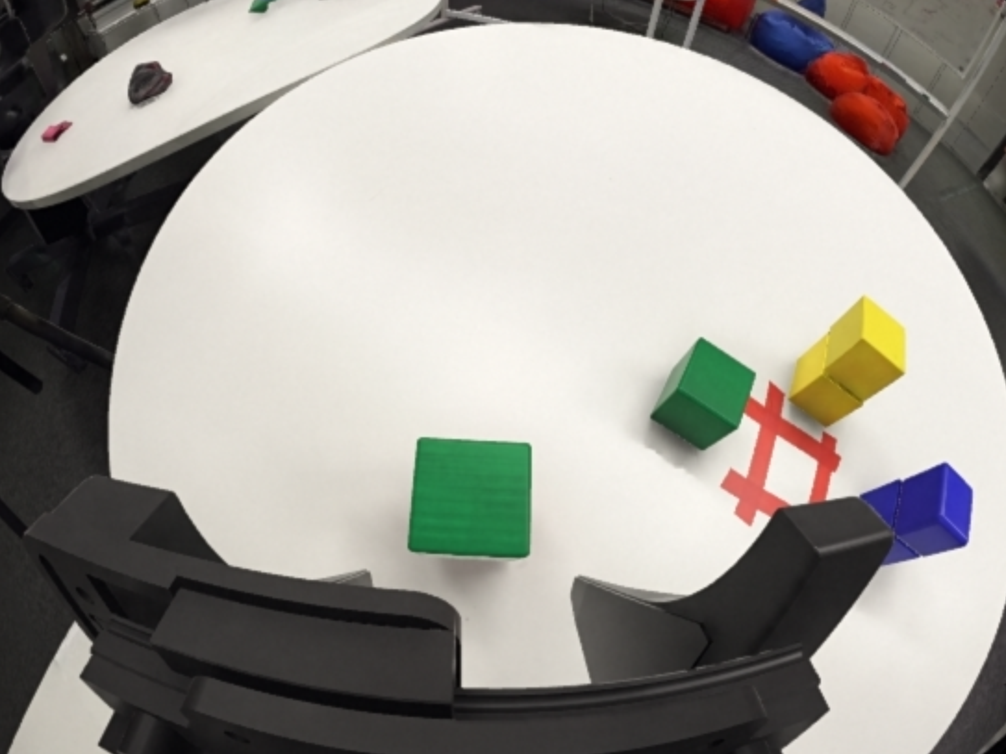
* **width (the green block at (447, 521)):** 49 millimeters
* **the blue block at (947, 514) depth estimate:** 167 millimeters
